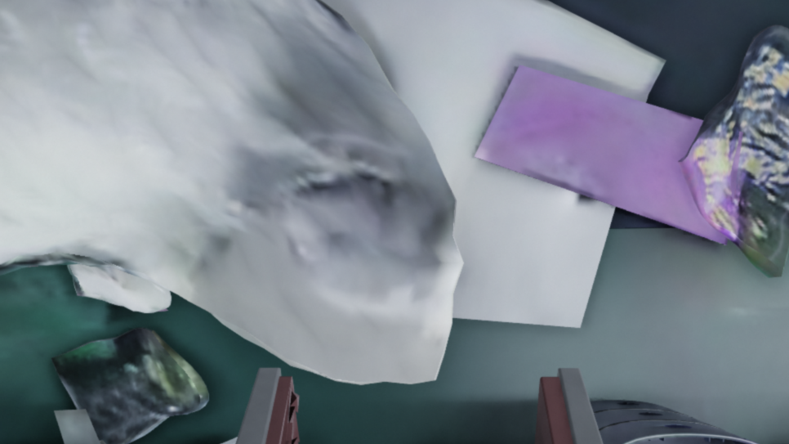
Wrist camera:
Current distance from fingertips to the purple paper slip at x=619, y=151? Tell me briefly. The gap from the gripper tips to the purple paper slip at x=619, y=151 is around 36.4cm.
Is the gripper to the left of the small crumpled clear bag at x=782, y=144 in the image? Yes.
If the gripper moves 80cm in the direction it points, is it still short of the small crumpled clear bag at x=782, y=144, or not? No.
